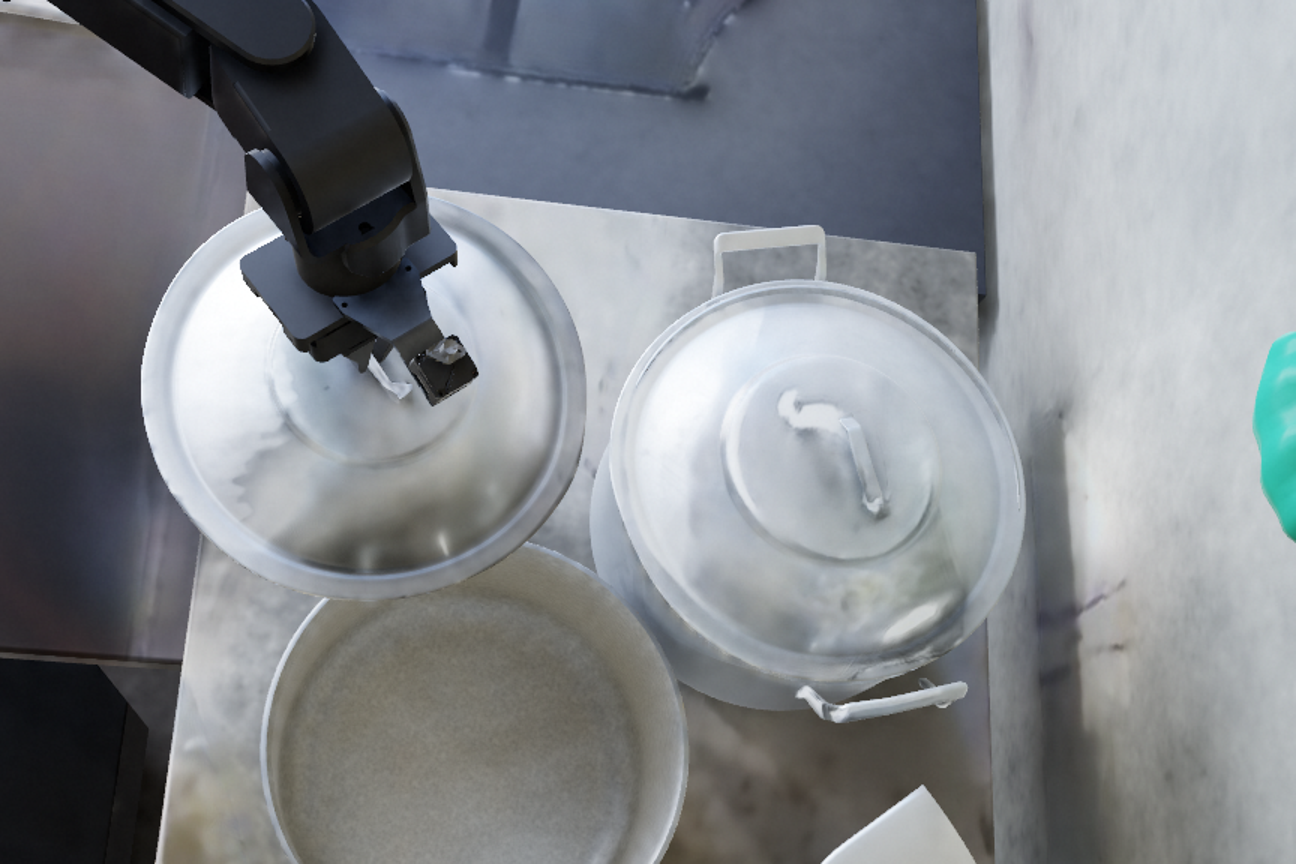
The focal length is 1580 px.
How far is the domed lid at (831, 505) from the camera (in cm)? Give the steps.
Real size ~ 27.0 cm
Edges: (726, 294), (913, 668)
Size in pixels = sqrt((913 - 726)**2 + (668 - 294)**2) = 418 px
Depth = focal length * real size / size in pixels = 1580 * 27.0 / 418 = 102.1 cm
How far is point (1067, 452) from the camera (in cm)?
130.6
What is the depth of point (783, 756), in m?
1.144
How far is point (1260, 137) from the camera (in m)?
1.053
